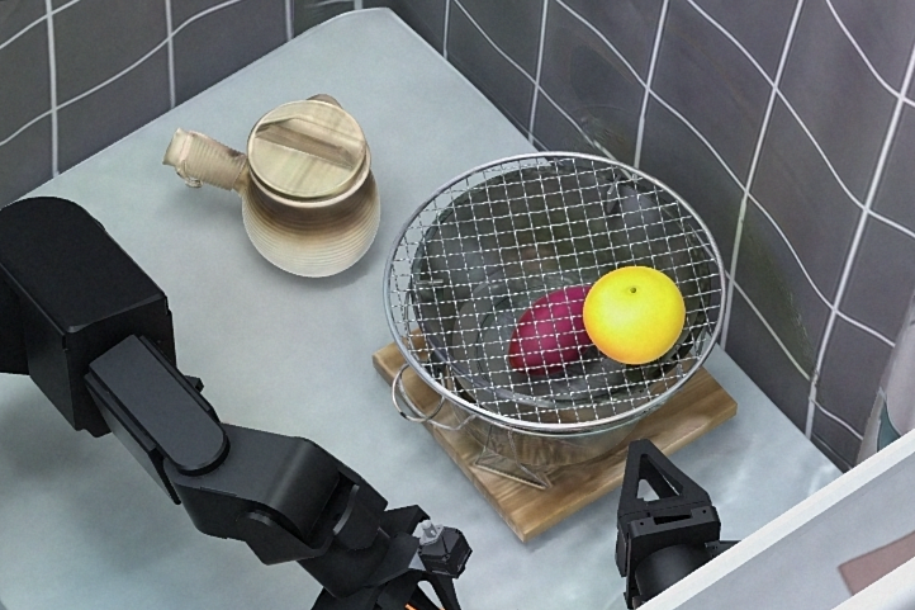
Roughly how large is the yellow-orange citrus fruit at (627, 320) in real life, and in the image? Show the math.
Actual size ≈ 7.3 cm
Opposite edges: (599, 349), (669, 279)
Size in pixels = √((669 − 599)² + (349 − 279)²) = 99 px
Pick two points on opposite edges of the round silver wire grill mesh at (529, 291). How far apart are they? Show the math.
Actual size ≈ 26.1 cm
Opposite edges: (382, 291), (727, 291)
Size in pixels = 727 − 382 = 345 px
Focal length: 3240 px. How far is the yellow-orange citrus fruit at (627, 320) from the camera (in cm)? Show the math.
Distance = focal length × actual size ÷ size in pixels = 3240 × 7.3 ÷ 99 = 238.9 cm
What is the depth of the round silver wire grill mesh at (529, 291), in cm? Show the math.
Distance = focal length × actual size ÷ size in pixels = 3240 × 26.1 ÷ 345 = 245.1 cm
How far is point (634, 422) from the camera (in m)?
2.540
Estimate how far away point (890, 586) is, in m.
1.483
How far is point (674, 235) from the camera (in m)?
2.485
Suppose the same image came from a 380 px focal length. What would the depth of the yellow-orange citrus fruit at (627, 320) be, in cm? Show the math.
Distance = focal length × actual size ÷ size in pixels = 380 × 7.3 ÷ 99 = 28.0 cm
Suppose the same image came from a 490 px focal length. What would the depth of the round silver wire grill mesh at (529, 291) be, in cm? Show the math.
Distance = focal length × actual size ÷ size in pixels = 490 × 26.1 ÷ 345 = 37.1 cm
